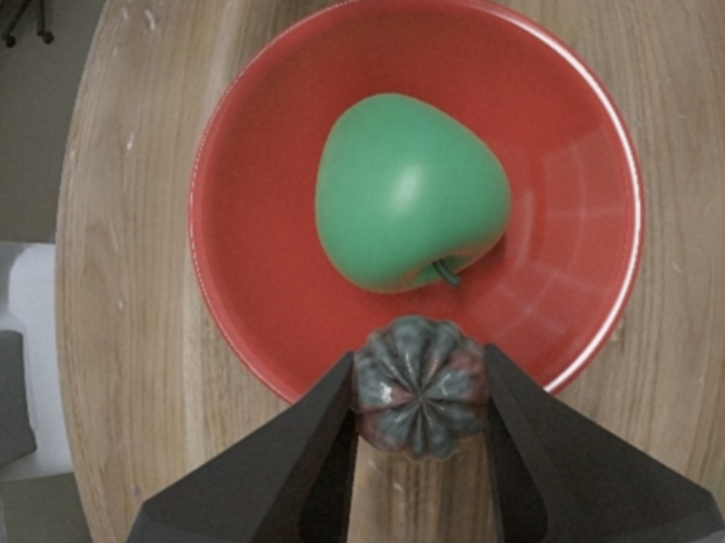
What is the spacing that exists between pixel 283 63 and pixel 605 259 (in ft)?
0.456

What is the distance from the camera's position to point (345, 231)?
0.119 metres

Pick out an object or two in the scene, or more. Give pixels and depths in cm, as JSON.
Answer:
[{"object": "small ribbed ball", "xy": [394, 394], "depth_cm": 9.7}, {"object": "green apple", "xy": [422, 229], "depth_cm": 11.1}]

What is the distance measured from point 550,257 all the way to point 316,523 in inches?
4.96

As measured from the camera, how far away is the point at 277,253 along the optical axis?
0.164 m

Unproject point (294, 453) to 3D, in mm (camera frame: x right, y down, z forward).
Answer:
(-12, 30, 63)

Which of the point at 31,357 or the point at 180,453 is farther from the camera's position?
the point at 31,357

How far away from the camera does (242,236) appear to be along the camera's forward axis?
15.5 cm

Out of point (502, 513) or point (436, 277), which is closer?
point (502, 513)

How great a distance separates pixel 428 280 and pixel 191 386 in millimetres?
141

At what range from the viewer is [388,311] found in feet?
0.559

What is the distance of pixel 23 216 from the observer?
4.092 feet

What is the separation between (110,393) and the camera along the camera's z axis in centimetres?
21.2

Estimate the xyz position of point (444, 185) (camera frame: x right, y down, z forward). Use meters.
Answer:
(0.022, -0.023, 0.108)

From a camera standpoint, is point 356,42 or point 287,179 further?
point 287,179

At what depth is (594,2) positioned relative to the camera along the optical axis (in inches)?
6.61

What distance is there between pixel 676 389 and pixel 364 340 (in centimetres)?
16.9

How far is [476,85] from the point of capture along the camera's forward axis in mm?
152
